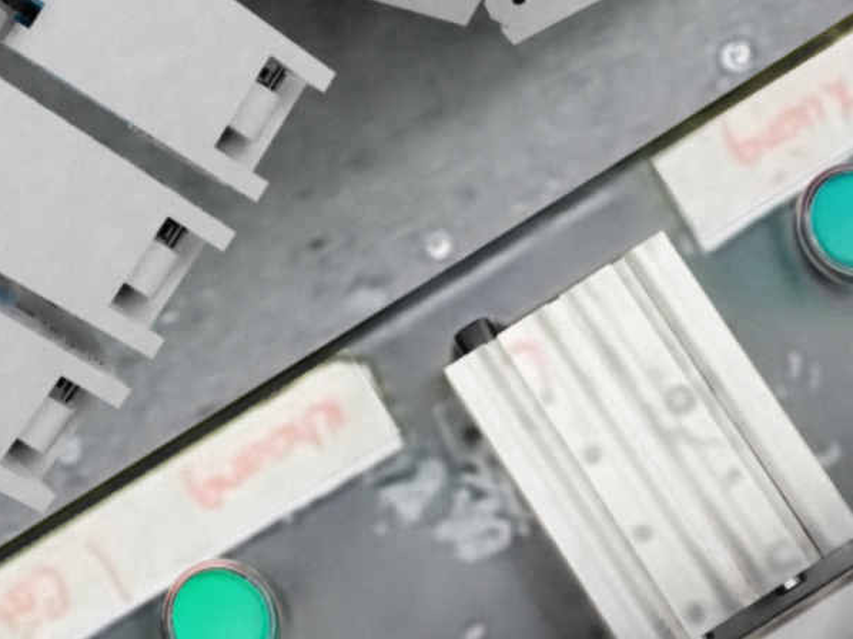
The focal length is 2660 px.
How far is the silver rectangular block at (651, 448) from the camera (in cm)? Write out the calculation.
True size ≈ 7.8 cm
Edges: (556, 301), (751, 604)
Size in the image = sqrt((751 - 556)^2 + (604 - 301)^2) = 360 px
Depth = focal length * true size / size in the image = 2660 * 7.8 / 360 = 57.6 cm
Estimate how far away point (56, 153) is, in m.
0.427
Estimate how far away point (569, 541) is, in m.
0.573
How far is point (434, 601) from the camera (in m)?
0.597
